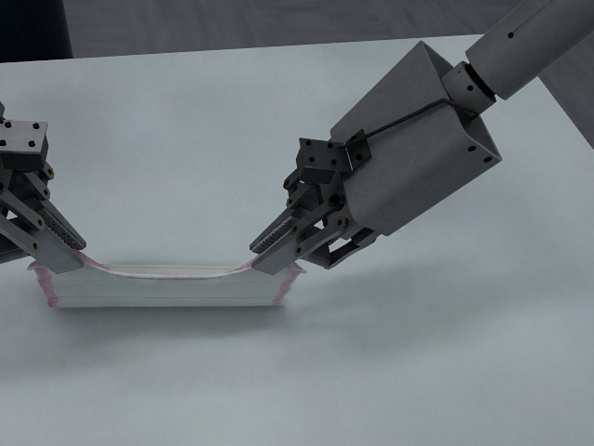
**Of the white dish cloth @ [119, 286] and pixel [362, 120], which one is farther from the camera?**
The white dish cloth @ [119, 286].

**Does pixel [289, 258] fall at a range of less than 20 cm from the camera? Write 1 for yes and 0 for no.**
0

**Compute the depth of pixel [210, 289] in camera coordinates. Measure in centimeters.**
51.6 cm.

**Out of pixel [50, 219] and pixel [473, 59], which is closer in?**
Pixel [473, 59].

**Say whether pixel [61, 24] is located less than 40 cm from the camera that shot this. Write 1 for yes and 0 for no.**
0

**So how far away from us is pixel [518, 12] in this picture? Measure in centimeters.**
30.9 cm.

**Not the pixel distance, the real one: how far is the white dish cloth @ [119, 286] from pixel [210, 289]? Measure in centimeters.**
8.3 cm.

